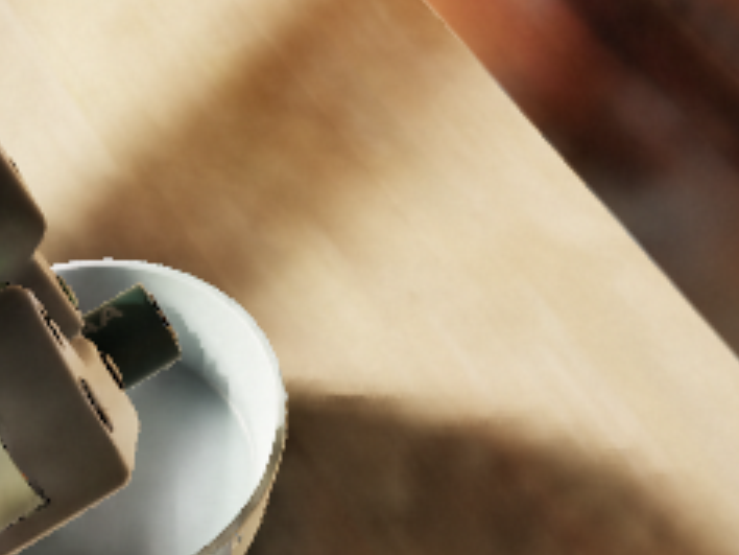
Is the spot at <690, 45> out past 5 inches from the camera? yes
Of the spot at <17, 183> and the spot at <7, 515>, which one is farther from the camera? the spot at <17, 183>
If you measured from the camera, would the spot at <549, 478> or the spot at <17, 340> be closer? The spot at <17, 340> is nearer.
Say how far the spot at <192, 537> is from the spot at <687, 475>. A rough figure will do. Around 4 inches.
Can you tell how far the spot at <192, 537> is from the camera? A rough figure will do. 12 inches from the camera.
